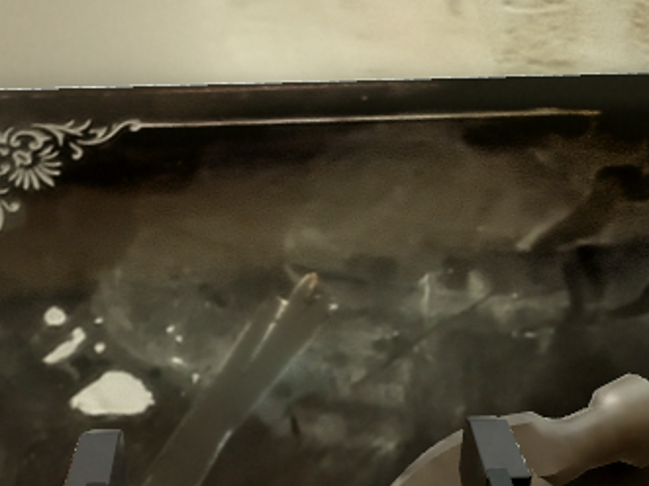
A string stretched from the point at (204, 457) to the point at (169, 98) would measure 0.135 metres.
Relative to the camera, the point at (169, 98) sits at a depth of 0.322 metres.
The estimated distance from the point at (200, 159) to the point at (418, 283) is 0.091 metres.
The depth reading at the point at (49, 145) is 0.313 metres.
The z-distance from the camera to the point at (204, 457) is 0.268 metres.
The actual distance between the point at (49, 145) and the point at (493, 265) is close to 0.166 metres.
